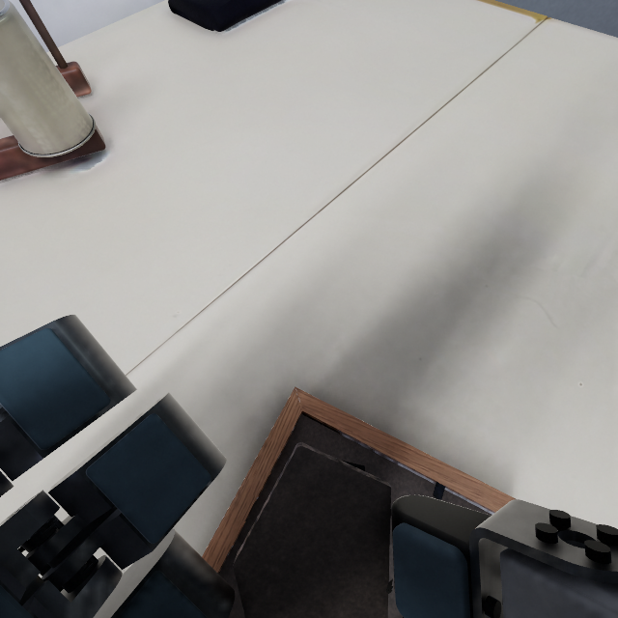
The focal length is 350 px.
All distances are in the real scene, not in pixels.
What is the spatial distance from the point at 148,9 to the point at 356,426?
57.5 centimetres

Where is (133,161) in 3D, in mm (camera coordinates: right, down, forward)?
(-154, -130, 312)

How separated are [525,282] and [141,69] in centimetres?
43.5

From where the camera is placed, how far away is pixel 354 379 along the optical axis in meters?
0.209

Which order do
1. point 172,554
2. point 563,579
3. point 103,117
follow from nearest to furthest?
point 563,579
point 172,554
point 103,117

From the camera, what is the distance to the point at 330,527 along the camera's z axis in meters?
0.099

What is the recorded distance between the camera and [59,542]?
0.074 meters

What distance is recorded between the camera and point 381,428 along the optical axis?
196 mm

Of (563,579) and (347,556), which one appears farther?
(347,556)

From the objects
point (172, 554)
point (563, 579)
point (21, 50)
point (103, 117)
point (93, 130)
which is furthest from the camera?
point (103, 117)

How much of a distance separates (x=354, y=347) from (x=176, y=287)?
0.129 m

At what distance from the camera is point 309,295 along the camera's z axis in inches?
9.39

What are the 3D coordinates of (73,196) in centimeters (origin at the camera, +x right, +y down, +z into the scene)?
(-19.5, -9.3, 29.3)

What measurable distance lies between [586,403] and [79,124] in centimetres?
39.8

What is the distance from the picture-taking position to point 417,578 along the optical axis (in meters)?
0.083

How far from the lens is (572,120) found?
1.047 ft

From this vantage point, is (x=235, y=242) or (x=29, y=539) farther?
(x=235, y=242)

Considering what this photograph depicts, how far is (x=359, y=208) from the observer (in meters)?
0.276

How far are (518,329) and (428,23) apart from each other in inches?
15.58

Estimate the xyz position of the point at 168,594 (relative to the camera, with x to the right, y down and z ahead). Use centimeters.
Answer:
(-3.4, 6.8, 8.5)

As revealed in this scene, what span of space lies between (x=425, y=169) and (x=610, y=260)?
0.147 metres

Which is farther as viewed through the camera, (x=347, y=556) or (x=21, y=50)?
(x=21, y=50)

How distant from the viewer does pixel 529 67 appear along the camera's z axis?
1.189 ft
